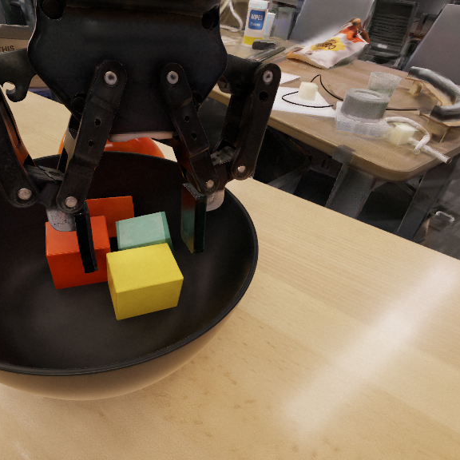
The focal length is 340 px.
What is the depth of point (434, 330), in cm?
23.0
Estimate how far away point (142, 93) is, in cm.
14.9
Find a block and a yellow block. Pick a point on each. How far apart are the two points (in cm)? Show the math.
Block: at (152, 231), depth: about 22.0 cm
Yellow block: at (134, 275), depth: about 19.5 cm
Difference across the image: about 2.5 cm
Depth difference = 22.0 - 19.5 = 2.5 cm
Straight-line distance = sqrt(difference across the image^2 + depth difference^2) = sqrt(2.5^2 + 2.5^2) = 3.5 cm
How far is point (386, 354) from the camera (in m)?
0.212
